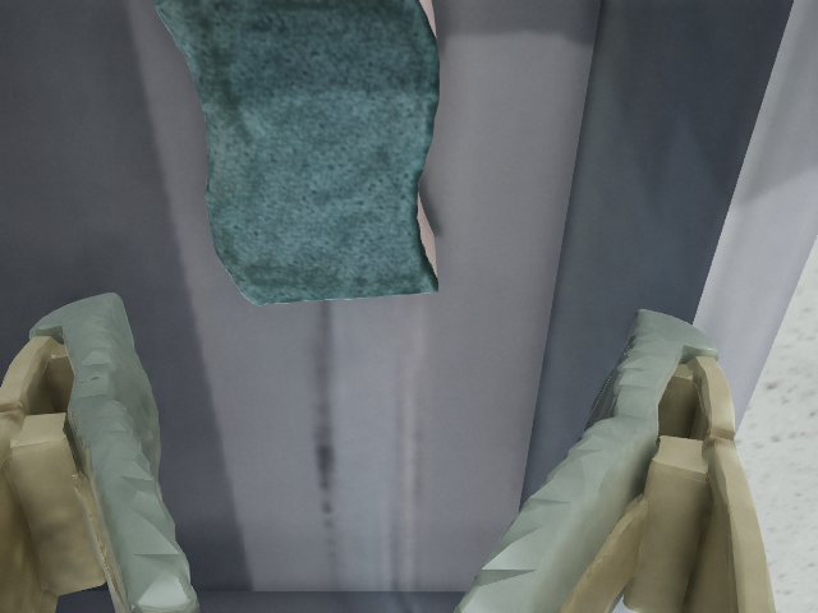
finger alignment to the point at (294,36) - Left by 1.0 in; up by 1.5 in
finger-to-point at (524,436) gap - 9.0 in
hand-frame displacement to the point at (169,107) - Left by 2.7 in; up by 0.3 in; forward by 4.8 in
the point at (294,36) forward offset from the gripper tips along the gripper's axis - 3.4 in
